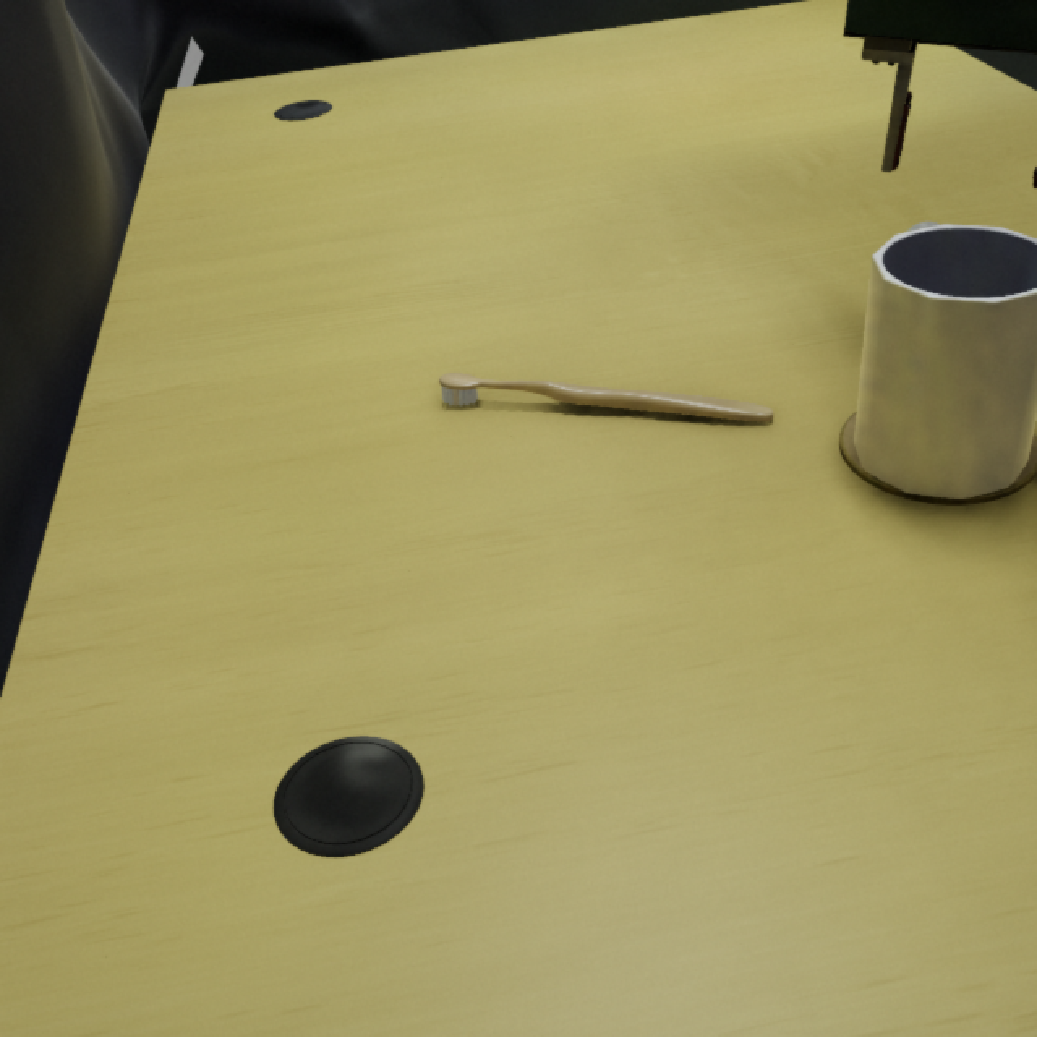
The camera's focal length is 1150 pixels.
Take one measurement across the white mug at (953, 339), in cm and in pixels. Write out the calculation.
Actual span: about 13.2 cm
Opposite edges: (938, 497), (964, 225)
Span in pixels = sqrt((964 - 938)^2 + (497 - 225)^2) = 273 px
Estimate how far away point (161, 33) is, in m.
1.466
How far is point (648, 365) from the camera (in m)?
0.696
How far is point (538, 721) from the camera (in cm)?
47.2
